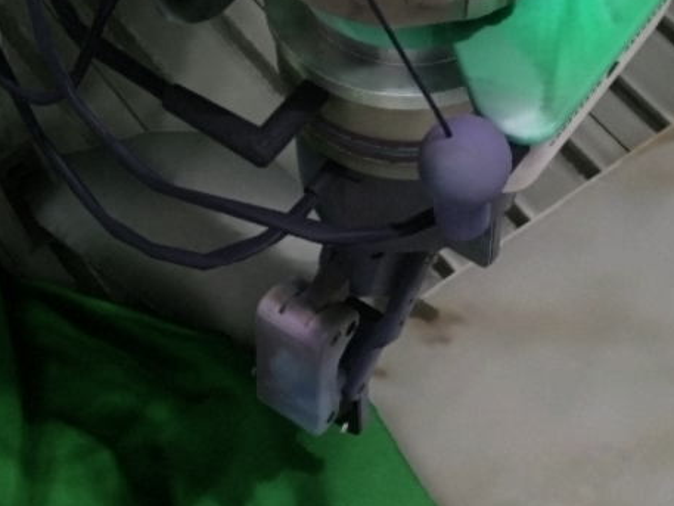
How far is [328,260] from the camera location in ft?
1.653

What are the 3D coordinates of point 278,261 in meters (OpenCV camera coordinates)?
(-0.026, 0.004, 0.671)

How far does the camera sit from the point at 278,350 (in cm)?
50.1

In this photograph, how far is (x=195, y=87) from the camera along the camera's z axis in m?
0.754

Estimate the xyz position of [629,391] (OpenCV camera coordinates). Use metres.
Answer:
(0.126, 0.060, 0.650)

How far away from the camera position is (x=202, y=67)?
761 millimetres

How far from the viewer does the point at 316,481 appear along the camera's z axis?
62.0 centimetres

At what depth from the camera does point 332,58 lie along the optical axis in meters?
0.418

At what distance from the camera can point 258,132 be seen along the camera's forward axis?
0.413m

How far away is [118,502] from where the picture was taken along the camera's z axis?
1.990ft

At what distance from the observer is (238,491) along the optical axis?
61.3 cm

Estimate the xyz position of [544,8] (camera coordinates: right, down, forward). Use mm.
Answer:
(55, -65, 399)
